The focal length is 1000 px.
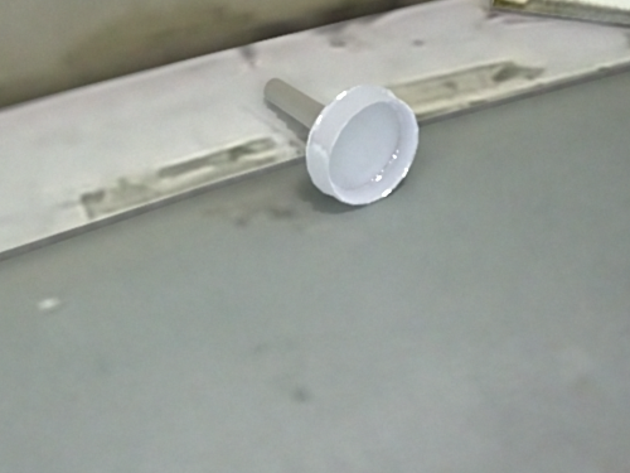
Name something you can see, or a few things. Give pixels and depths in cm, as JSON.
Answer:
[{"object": "white round holder", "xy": [347, 140], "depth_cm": 45.5}]

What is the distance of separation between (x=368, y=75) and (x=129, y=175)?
0.476 ft

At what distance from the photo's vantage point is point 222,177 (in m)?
0.47

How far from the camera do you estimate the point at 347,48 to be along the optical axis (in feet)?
1.81

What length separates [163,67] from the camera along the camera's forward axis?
0.53m

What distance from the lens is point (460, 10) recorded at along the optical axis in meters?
0.58

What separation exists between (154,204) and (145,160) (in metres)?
0.03

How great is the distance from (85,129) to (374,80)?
0.503ft

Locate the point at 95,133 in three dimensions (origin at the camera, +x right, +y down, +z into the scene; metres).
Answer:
(-0.109, -0.051, 0.489)

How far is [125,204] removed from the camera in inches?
17.83

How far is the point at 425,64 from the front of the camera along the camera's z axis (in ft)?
1.78

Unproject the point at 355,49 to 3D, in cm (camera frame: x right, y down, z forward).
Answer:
(2.2, -10.1, 55.1)

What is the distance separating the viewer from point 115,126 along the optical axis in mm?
494

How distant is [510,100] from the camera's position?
1.735 ft
